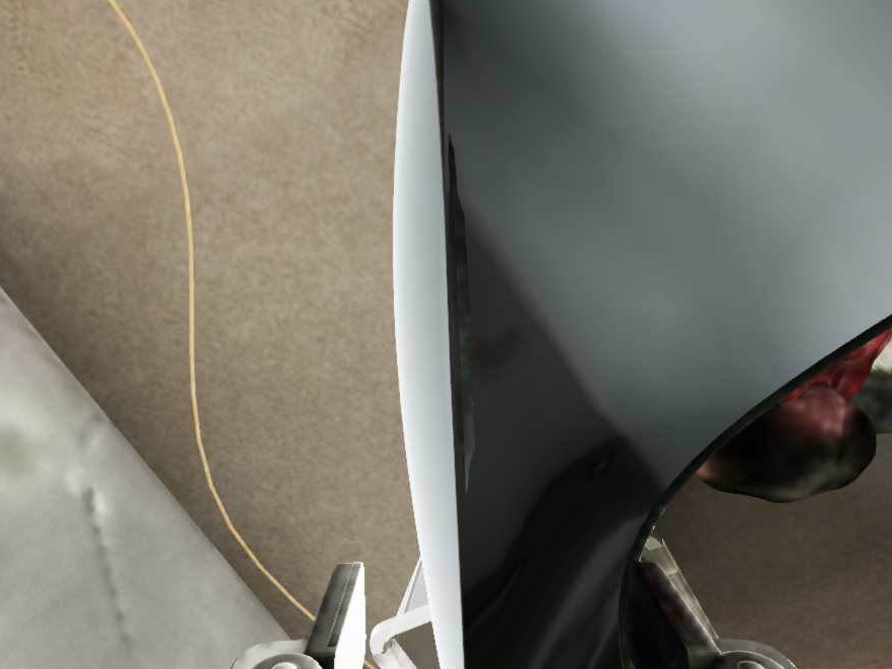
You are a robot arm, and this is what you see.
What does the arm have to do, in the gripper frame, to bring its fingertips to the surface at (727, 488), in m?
The fingertips will meet the surface at (727, 488) after a gripper-frame move of 0.166 m to the right, 0.063 m down and 0.258 m forward.
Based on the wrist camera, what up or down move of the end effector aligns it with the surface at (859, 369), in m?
Shift 0.016 m up to line up.
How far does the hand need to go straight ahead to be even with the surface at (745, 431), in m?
Still 0.238 m.
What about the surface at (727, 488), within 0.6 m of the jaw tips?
Yes.
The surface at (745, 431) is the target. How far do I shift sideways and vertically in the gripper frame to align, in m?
Move the gripper 0.167 m to the right and 0.021 m down.
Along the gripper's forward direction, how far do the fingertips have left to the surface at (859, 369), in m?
0.239 m more.
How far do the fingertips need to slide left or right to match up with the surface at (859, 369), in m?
About 0.232 m to the right, I think.
